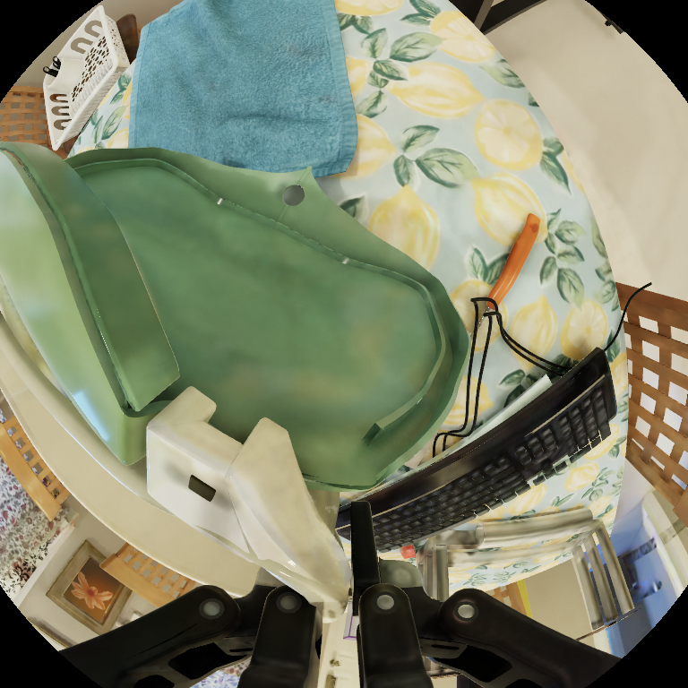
Let me know the depth of the point at <461, 649>. (in millimetres)

Estimated at 37 mm.

Let me know the depth of the black keyboard seen at <518, 441>. (in millimetres)

Estimated at 282 mm.

Let me know the depth of the point at <524, 539>. (in millimetres)

Estimated at 352 mm.

